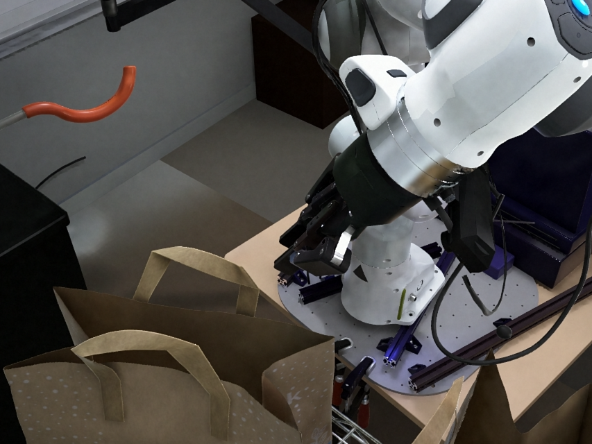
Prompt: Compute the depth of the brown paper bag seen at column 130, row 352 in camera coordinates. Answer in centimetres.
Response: 82.7

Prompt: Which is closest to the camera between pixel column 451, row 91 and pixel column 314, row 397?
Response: pixel column 451, row 91

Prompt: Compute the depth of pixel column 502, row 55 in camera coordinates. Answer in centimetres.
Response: 48.7

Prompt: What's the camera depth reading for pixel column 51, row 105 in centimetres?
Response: 75.8

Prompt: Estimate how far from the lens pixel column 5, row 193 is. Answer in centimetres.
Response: 188.2

